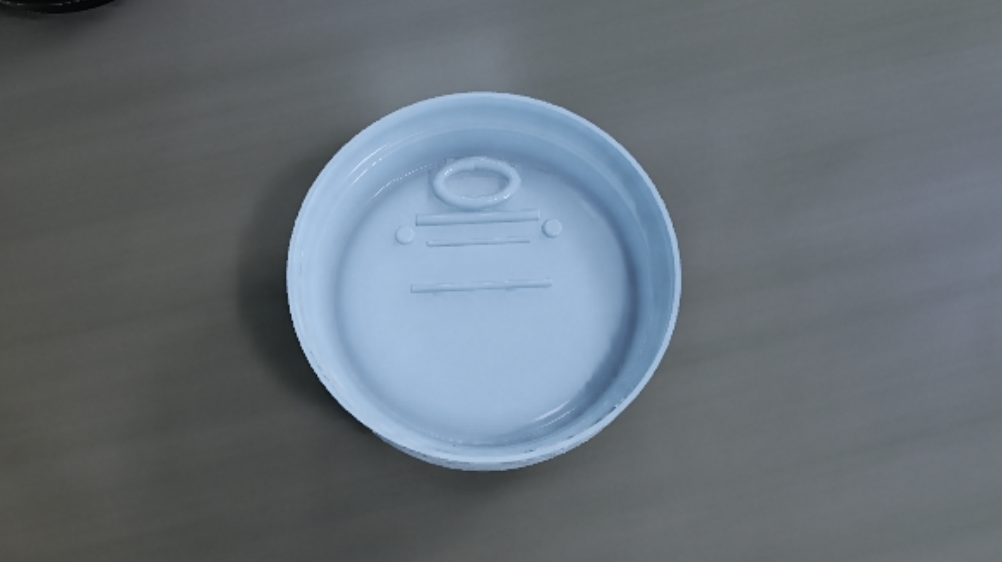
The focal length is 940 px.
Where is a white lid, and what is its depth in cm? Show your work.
Position in the image: (502, 321)
Edge pixels: (483, 93), (483, 463)
Size in pixels = 463 − 93 = 370 px
Physical size ≈ 8.3 cm
Depth = focal length × physical size ÷ size in pixels = 940 × 8.3 ÷ 370 = 21.1 cm
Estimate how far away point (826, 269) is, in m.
0.254
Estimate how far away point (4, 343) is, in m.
0.249
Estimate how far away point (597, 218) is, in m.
0.219
